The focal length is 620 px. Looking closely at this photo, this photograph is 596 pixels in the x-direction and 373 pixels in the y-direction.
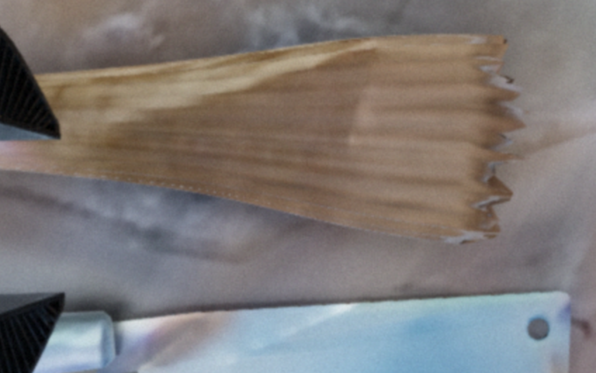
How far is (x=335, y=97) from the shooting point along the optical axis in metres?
0.194

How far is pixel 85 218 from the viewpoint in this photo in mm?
251

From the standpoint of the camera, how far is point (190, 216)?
0.251 meters

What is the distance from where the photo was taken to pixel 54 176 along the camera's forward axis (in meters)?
0.251

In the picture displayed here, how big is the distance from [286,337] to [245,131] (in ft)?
0.301

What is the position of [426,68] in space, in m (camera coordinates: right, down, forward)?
(0.039, -0.036, 0.191)

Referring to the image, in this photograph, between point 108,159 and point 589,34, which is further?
point 589,34

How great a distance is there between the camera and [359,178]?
195 millimetres

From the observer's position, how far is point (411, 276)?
0.825 ft

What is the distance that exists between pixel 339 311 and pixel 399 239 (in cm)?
3.8

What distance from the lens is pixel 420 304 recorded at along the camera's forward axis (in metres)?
0.248

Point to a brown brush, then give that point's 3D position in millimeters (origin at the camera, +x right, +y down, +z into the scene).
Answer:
[383,111], at (26, -22, 189)

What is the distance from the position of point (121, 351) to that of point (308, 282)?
8.1 cm

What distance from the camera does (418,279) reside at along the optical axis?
25.2 cm

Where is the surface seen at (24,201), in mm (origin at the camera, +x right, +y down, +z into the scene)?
(-113, 6, 251)

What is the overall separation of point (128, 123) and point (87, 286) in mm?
82

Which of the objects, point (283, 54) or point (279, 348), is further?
point (279, 348)

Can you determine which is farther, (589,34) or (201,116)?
(589,34)
